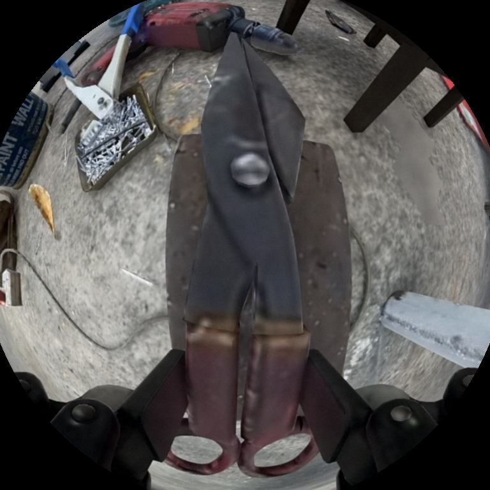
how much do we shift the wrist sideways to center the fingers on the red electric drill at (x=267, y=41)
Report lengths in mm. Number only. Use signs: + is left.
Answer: -25
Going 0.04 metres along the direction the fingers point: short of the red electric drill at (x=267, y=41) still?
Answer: No
